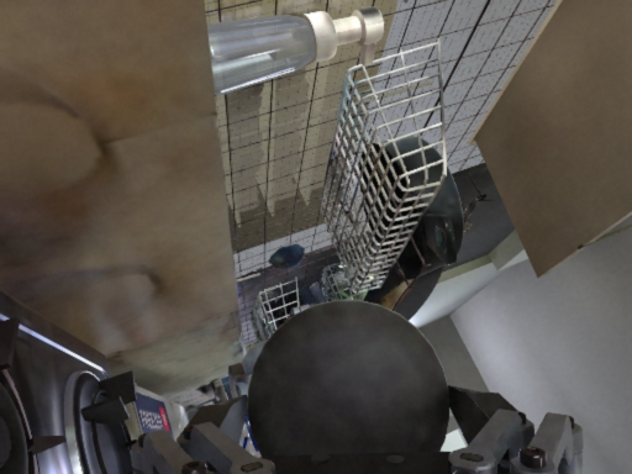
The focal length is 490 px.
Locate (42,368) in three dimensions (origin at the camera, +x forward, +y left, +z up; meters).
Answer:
(0.506, 0.280, -0.134)

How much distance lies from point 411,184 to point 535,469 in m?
0.557

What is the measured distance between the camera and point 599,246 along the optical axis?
5.740 ft

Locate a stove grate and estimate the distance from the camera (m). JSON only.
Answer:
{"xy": [112, 389], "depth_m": 0.626}

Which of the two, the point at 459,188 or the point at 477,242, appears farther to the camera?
the point at 477,242

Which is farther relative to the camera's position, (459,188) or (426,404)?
(459,188)

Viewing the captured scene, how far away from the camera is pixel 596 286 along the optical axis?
5.982 feet

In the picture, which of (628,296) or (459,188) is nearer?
(459,188)

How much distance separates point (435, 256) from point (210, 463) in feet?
1.912

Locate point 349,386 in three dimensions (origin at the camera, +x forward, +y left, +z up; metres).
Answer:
(0.202, -0.014, -0.061)

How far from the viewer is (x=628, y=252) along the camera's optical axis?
1.639 metres

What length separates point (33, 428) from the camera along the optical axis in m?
0.439

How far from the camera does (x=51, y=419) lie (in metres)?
0.484

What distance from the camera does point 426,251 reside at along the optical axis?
2.188ft

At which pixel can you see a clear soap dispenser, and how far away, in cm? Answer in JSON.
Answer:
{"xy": [257, 40], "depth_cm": 41.2}

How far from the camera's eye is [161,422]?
44.50 inches

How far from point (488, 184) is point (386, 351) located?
1.084m

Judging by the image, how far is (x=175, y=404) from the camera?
1423mm

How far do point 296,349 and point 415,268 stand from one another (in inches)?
23.63
